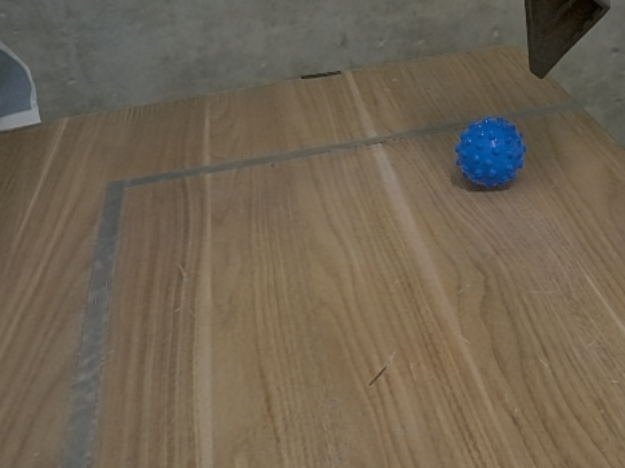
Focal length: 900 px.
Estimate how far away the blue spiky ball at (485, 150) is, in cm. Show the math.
True span ≈ 6.0 cm
Opposite edges: (457, 144), (524, 159)
Span in the image = √((524 − 457)² + (159 − 144)²) = 69 px
Depth = focal length × true span ÷ span in the image = 900 × 6.0 ÷ 69 = 78.3 cm
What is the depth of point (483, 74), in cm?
105.1
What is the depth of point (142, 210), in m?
0.848
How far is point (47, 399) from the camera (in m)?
0.617
